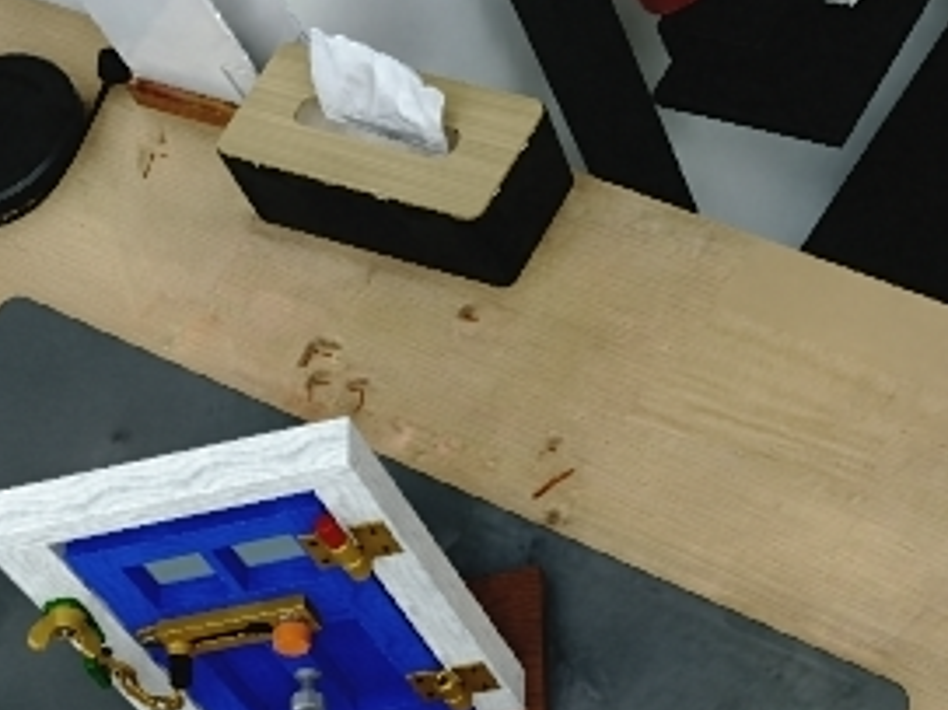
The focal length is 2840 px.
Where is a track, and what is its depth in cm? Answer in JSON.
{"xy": [211, 634], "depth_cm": 169.6}
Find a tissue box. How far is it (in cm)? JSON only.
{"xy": [323, 204], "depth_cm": 200.5}
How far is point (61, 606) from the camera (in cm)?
168.2
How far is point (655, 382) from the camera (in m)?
1.884
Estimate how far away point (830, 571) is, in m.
1.767
